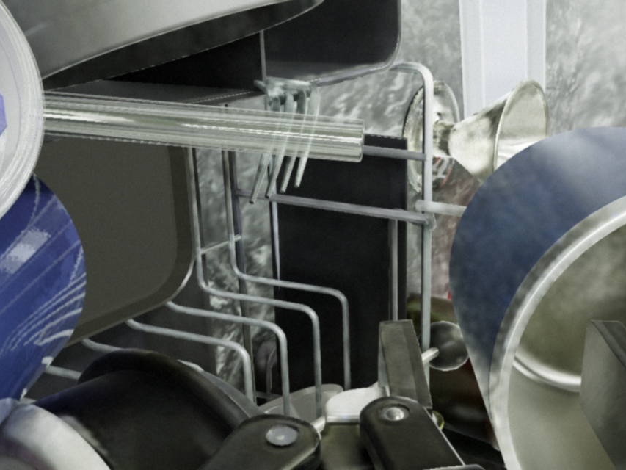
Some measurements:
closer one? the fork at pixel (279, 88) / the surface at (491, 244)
The surface at (491, 244) is in front.

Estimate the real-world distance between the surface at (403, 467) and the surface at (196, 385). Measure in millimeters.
103 millimeters or so.

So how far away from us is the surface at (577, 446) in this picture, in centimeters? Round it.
Around 20 centimeters.

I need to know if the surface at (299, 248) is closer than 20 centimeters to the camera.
nope

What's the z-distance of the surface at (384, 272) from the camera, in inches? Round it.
The camera is 14 inches from the surface at (384, 272).

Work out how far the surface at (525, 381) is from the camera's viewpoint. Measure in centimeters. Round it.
It's about 23 centimeters away.

